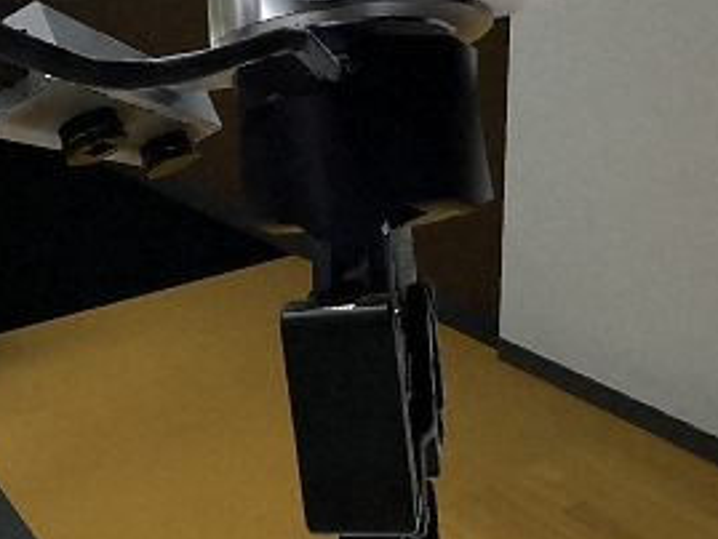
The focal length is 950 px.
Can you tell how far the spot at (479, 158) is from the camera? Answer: 28.2 centimeters
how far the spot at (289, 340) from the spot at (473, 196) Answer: 7.9 centimeters
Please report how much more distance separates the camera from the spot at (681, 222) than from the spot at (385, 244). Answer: 188.2 centimeters
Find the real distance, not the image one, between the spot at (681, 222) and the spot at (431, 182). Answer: 199.0 centimeters
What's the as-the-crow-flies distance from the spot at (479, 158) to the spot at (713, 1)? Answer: 186.1 centimeters
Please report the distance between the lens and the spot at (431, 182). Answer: 26.3 centimeters
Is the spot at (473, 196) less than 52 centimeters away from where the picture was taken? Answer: yes
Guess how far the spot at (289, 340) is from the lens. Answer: 22.8 centimeters
